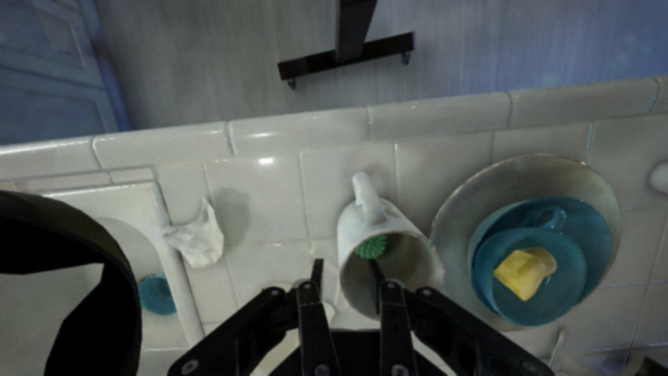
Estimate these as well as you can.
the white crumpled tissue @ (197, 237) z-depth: 24.4 cm
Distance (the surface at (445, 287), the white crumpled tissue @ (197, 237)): 30.9 cm
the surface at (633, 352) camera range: 30.9 cm
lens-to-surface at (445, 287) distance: 26.4 cm
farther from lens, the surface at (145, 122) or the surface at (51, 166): the surface at (145, 122)
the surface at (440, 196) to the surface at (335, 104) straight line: 95.3 cm
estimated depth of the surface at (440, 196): 25.3 cm
